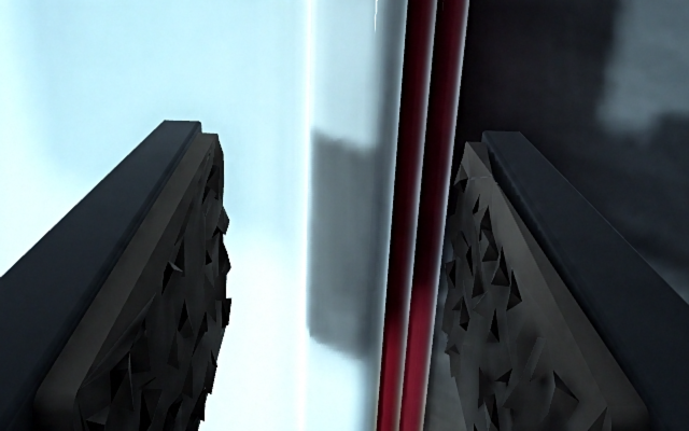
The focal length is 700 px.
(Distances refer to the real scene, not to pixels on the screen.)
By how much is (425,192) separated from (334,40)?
0.094 ft

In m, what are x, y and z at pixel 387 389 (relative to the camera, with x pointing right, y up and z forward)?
(0.006, -0.024, 0.098)

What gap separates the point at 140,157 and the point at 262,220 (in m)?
0.048

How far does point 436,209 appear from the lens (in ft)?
0.314

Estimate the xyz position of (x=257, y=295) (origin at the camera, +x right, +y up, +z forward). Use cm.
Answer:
(-1.5, -1.3, 11.8)

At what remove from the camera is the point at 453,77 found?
8.9 centimetres

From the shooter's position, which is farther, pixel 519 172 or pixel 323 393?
pixel 323 393

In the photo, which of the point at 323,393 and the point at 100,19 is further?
the point at 100,19

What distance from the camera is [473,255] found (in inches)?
2.68

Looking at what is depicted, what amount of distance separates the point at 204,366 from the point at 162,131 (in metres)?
0.024

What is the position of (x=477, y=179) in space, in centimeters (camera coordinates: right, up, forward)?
(1.3, 0.3, 6.8)

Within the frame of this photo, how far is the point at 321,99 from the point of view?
77 mm

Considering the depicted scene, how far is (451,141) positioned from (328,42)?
1.06 inches

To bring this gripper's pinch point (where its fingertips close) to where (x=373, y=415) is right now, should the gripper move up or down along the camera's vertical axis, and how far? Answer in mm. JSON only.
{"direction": "down", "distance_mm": 24}

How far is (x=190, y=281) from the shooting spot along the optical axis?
0.199 ft

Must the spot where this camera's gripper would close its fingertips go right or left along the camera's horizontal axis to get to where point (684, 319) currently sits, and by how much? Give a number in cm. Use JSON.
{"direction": "right", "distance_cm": 2.1}

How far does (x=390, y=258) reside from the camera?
0.090m

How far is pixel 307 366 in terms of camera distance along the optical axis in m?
0.092

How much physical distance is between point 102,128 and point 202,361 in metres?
0.069

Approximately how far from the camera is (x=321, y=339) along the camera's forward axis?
0.088 m

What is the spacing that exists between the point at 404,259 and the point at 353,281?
11 mm

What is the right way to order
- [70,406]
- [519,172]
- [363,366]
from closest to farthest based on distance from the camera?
[70,406] → [519,172] → [363,366]

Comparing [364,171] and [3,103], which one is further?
[3,103]

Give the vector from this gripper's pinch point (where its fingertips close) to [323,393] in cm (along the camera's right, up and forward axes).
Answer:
(-0.2, -2.0, 1.1)

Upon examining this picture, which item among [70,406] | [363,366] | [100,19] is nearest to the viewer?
[70,406]

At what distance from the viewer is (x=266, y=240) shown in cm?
11.3

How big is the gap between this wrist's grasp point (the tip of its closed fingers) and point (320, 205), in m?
0.005
